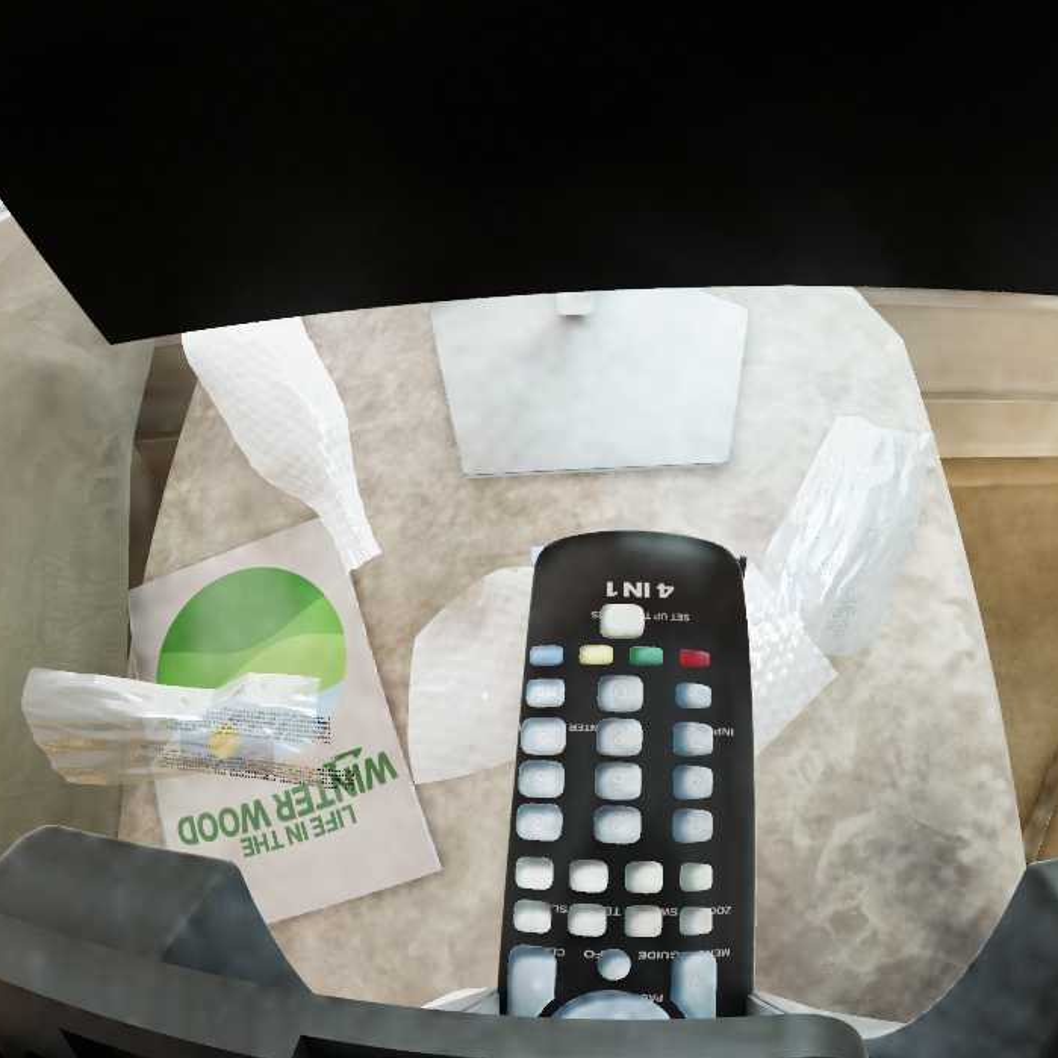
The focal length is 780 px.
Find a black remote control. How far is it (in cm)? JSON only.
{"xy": [604, 639], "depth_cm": 14.9}
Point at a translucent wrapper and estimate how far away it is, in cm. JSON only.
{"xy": [839, 519], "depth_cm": 44.6}
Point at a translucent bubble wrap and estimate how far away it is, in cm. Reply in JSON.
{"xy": [289, 426], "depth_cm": 45.9}
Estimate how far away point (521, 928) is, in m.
0.128
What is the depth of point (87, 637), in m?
0.362
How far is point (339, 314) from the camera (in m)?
0.560
